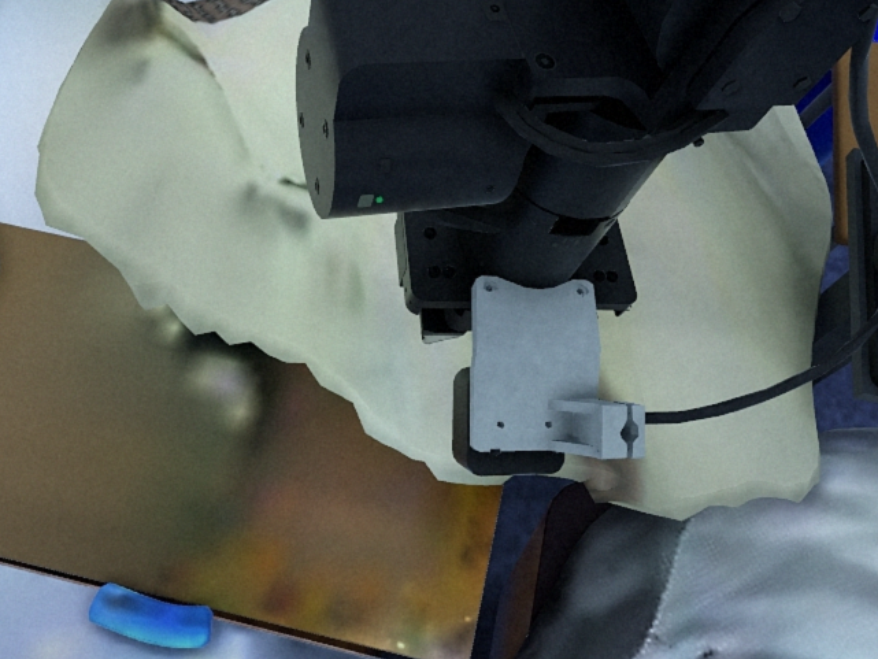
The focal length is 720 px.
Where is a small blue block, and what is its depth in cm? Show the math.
Position in the image: (132, 610)
Edges: (91, 603), (212, 632)
Size in the image = √((212 - 91)² + (632 - 603)²) = 124 px
True size ≈ 7.1 cm
Distance = focal length × true size / size in the image = 720 × 7.1 / 124 = 41.2 cm
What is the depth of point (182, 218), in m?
0.386
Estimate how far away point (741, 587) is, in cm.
49.5
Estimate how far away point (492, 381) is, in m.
0.277
